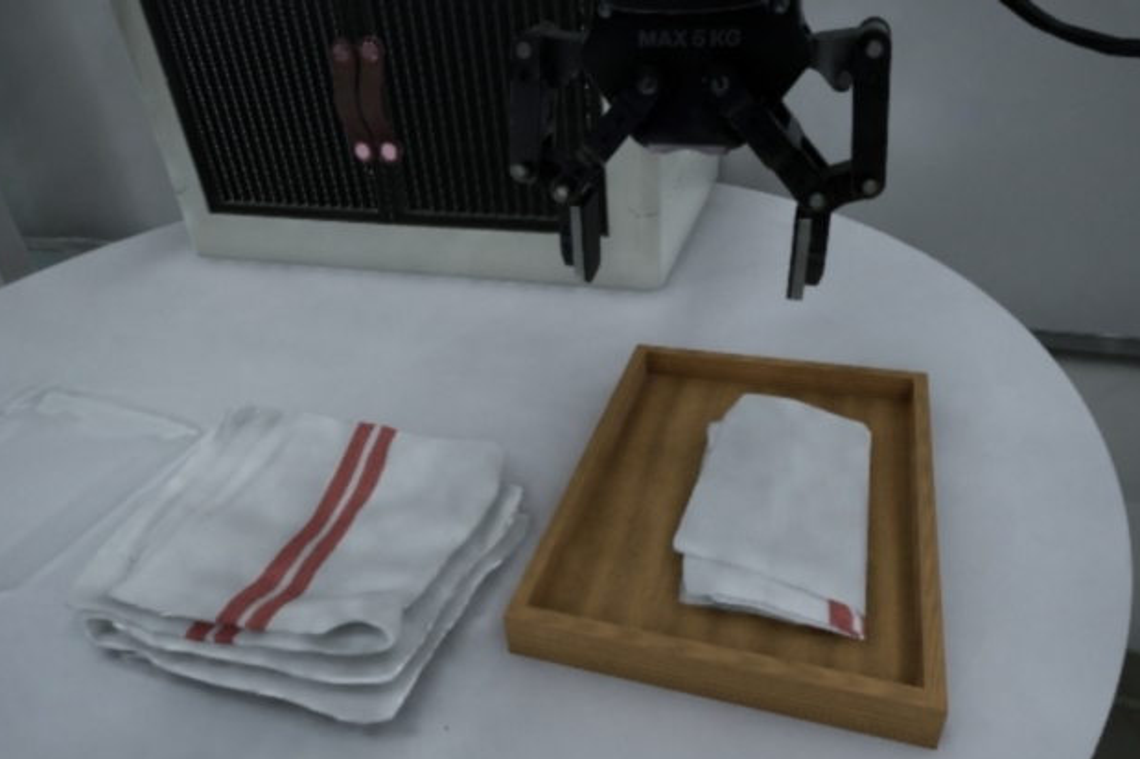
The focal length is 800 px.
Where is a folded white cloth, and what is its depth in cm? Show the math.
Pixel: (803, 511)
Opposite edges: (692, 491), (867, 527)
Span in pixels = √((867 - 692)² + (527 - 491)²) = 179 px
Actual span ≈ 8.7 cm
Distance = focal length · actual span / span in pixels = 800 · 8.7 / 179 = 38.9 cm
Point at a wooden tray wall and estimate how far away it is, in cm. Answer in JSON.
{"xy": [538, 590], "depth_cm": 37.2}
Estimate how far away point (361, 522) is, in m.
0.407
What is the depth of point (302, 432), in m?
0.453
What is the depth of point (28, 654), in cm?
38.8
